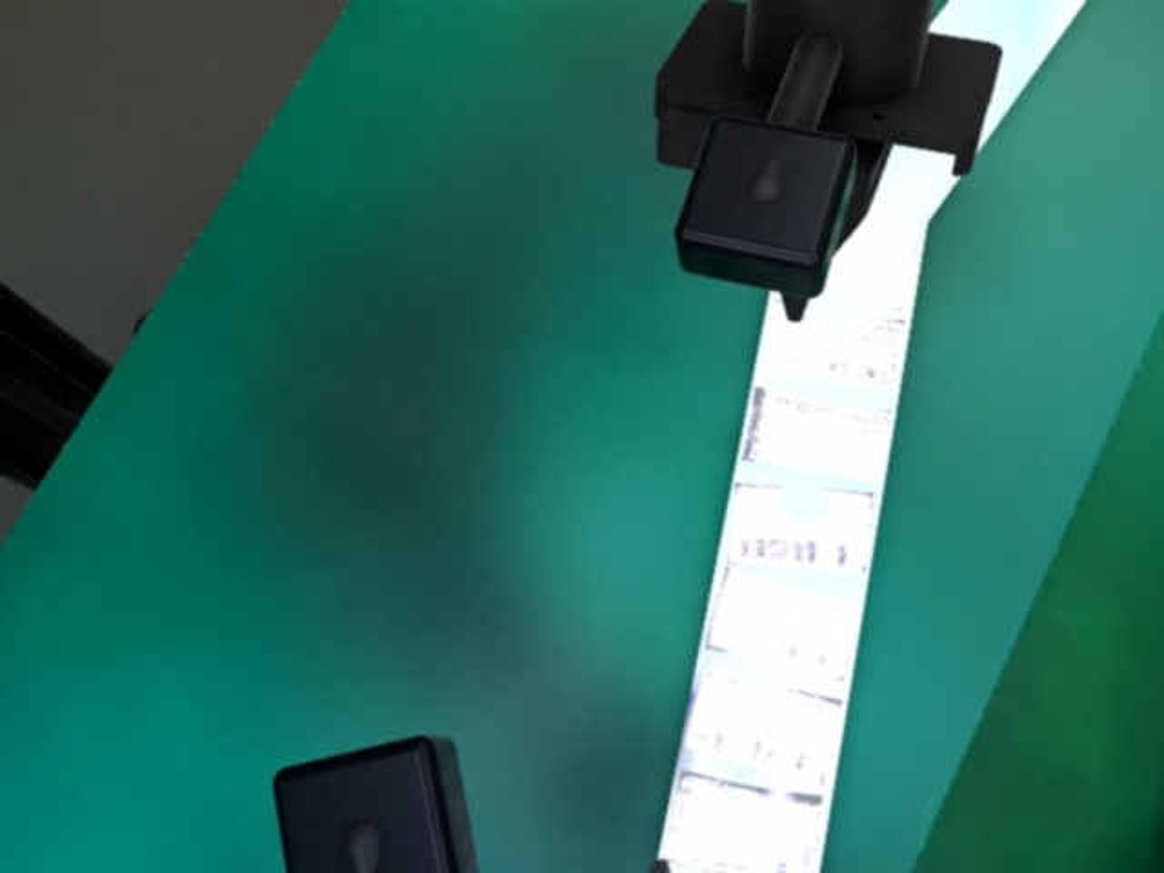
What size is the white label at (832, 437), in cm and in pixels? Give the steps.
Real span: about 5.9 cm
Opposite edges: (749, 423), (888, 447)
Span in pixels = sqrt((888 - 749)^2 + (447 - 423)^2) = 141 px
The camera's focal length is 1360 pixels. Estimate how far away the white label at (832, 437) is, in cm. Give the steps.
Depth = focal length * real span / span in pixels = 1360 * 5.9 / 141 = 56.9 cm
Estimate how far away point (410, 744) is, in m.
0.319
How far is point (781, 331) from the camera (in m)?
0.590
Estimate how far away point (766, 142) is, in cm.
37.3
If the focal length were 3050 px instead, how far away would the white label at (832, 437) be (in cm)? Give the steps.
Depth = focal length * real span / span in pixels = 3050 * 5.9 / 141 = 127.6 cm
